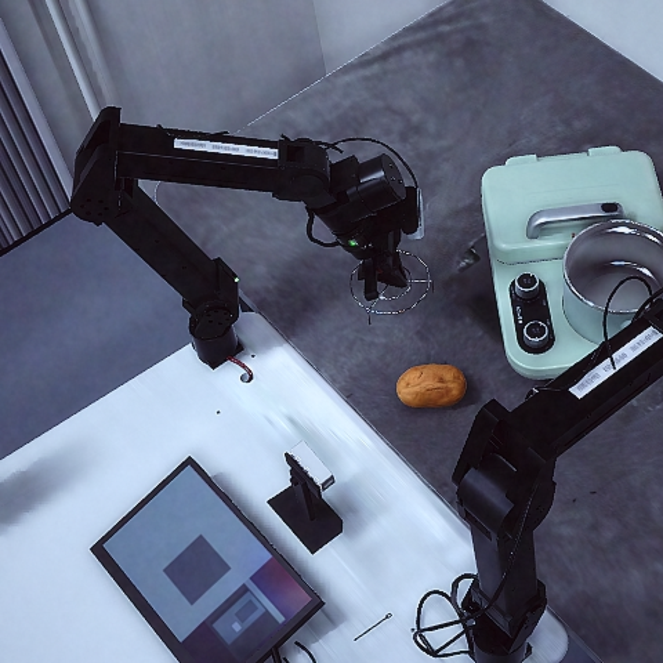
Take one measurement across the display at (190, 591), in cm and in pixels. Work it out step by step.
Physical span ≈ 17.3 cm
Endpoints: (151, 627), (258, 529)
Apparent span = √((258 − 151)² + (627 − 529)²) = 145 px
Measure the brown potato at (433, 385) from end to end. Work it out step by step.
Physical span ≈ 9.6 cm
Endpoints: (396, 385), (466, 385)
Apparent span = 466 − 396 = 70 px
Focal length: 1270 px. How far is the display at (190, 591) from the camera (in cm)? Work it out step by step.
Depth = focal length × physical span / apparent span = 1270 × 17.3 / 145 = 151.5 cm
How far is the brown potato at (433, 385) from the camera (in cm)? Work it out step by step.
Depth = focal length × physical span / apparent span = 1270 × 9.6 / 70 = 174.2 cm
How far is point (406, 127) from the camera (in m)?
2.06
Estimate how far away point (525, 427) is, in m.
1.18
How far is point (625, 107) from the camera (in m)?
2.06
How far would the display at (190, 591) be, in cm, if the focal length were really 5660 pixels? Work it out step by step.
Depth = focal length × physical span / apparent span = 5660 × 17.3 / 145 = 675.3 cm
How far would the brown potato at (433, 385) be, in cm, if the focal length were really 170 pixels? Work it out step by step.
Depth = focal length × physical span / apparent span = 170 × 9.6 / 70 = 23.3 cm
